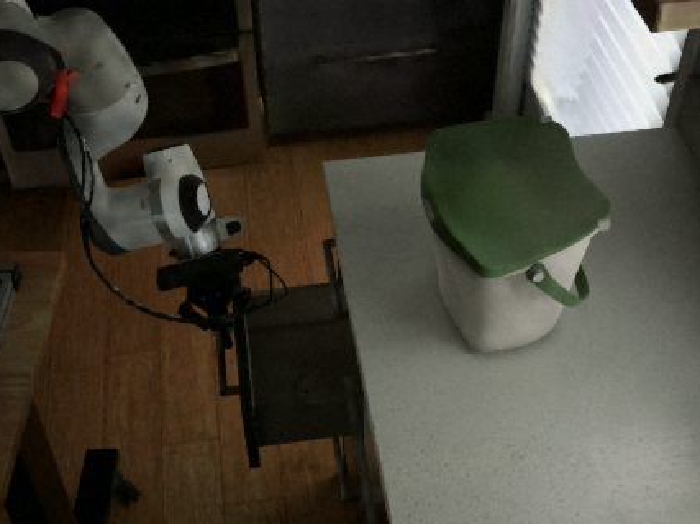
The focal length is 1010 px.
Estimate depth: the white bin at [540, 212].
Options: 0.72 meters | 1.28 meters
1.28 meters
The drawer at [400, 64] is how far from the white bin at [540, 212]?
Options: 2.49 meters | 1.74 meters
1.74 meters
Which is closer: the spot at [210, 66], the spot at [72, 521]?
Options: the spot at [210, 66] | the spot at [72, 521]
the spot at [72, 521]
Looking at this photo, what's the depth of the spot at [290, 112]?
Options: 2.99 meters | 1.41 meters | 2.05 meters | 0.97 meters
2.99 meters
Distance of the drawer at [400, 64] from the lens?
Options: 4.24 meters | 6.13 meters | 2.94 meters
2.94 meters
